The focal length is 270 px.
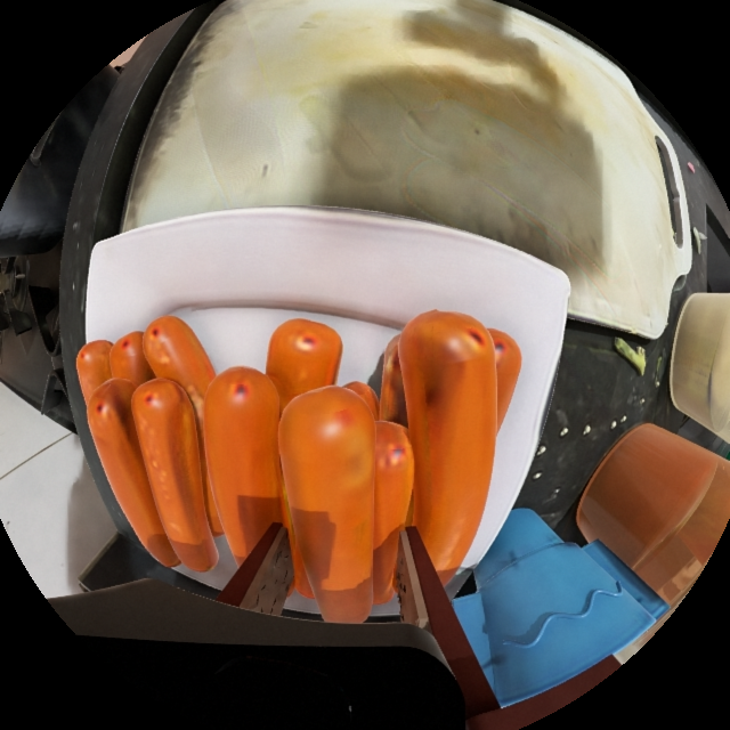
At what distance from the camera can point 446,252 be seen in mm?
84

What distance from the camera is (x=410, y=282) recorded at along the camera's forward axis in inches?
3.58

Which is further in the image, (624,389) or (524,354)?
(624,389)

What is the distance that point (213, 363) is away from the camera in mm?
112

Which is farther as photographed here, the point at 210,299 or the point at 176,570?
the point at 176,570

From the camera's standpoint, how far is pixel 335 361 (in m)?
0.09

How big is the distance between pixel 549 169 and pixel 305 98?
0.395 ft

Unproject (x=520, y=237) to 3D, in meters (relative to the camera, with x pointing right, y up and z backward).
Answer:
(0.068, 0.055, -0.096)

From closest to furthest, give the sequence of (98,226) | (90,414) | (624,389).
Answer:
1. (90,414)
2. (98,226)
3. (624,389)

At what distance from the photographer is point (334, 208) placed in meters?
0.08

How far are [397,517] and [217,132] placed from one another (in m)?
0.18

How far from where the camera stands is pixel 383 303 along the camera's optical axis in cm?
9.7

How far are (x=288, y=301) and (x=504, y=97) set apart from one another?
152 millimetres

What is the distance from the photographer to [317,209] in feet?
0.26

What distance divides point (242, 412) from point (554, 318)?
11.5cm

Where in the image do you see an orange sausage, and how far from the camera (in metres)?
(337,569), 0.064 metres

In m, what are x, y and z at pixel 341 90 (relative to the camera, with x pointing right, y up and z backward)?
(-0.011, 0.126, -0.080)

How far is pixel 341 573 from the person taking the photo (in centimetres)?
6.5
